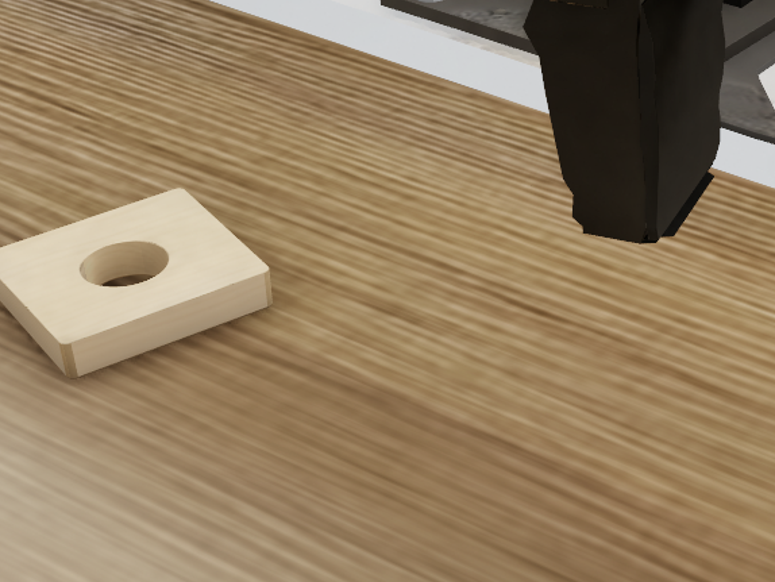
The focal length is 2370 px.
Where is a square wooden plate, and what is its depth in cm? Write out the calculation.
Position in the image: (61, 299)
Endpoints: (17, 320), (242, 244)
Apparent span = sqrt((242 - 17)**2 + (320 - 244)**2) = 237 px
Real span ~ 4.9 cm
Depth = focal length * real span / apparent span = 2370 * 4.9 / 237 = 49.0 cm
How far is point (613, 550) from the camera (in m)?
0.43
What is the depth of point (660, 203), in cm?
30.0
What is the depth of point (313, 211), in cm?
52.5
